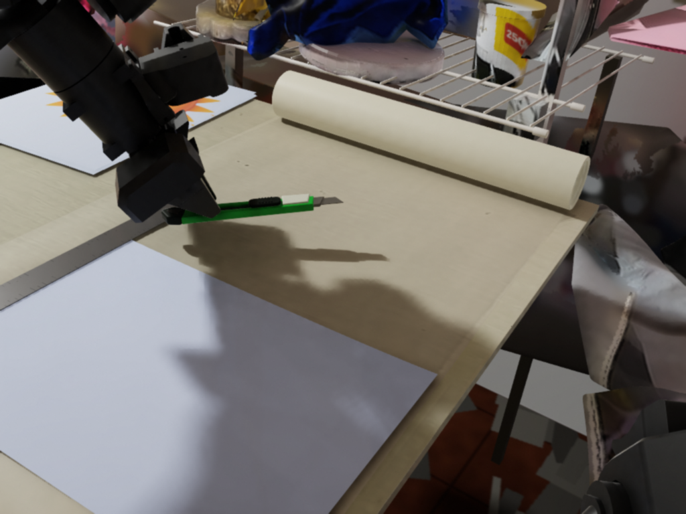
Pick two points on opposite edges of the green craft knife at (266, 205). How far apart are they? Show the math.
True size ~ 13.4 cm
Edges: (183, 215), (338, 198)
Size in pixels = sqrt((338 - 183)**2 + (215 - 198)**2) = 156 px
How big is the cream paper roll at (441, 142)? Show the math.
True size ~ 37.4 cm
Edges: (272, 94), (584, 184)
Size in pixels = sqrt((584 - 272)**2 + (184 - 94)**2) = 325 px
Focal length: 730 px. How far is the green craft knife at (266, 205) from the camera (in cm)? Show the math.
Distance = focal length * true size / size in pixels = 730 * 13.4 / 156 = 62.7 cm
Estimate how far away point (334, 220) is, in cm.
69.2
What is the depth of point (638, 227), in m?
1.167
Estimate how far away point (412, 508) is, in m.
1.427
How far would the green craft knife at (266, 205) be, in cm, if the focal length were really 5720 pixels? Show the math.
Distance = focal length * true size / size in pixels = 5720 * 13.4 / 156 = 491.3 cm
